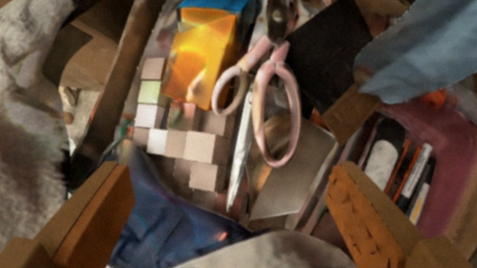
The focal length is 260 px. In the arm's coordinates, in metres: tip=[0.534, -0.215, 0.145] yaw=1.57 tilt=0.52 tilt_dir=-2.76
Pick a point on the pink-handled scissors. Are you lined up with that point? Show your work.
Pink-handled scissors: at (273, 13)
Spot straight below the gripper: (265, 170)
Error right in the image ≈ 0.011 m
Error up in the image ≈ 0.130 m
Image right, in the arm's axes = (cos(yaw), sin(yaw)) = (cos(1.57), sin(1.57)) = (0.001, 1.000)
Image up, in the arm's axes = (-sin(yaw), cos(yaw)) = (-1.000, 0.001)
Move = error right * image right + error up * image up = 0.011 * (0.001, 1.000) + 0.130 * (-1.000, 0.001) = (-0.130, 0.011) m
Goal = tip + move = (0.534, -0.215) + (-0.130, 0.011) = (0.404, -0.204) m
Distance to move = sqrt((-0.130)^2 + 0.011^2) = 0.130 m
Lined up (within 0.02 m)? 0.130 >= 0.02, so no
